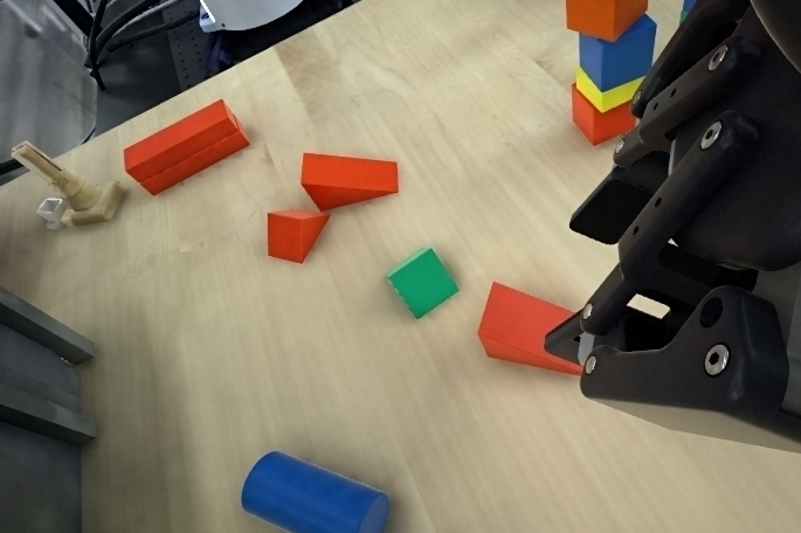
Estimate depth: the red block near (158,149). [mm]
~375 mm
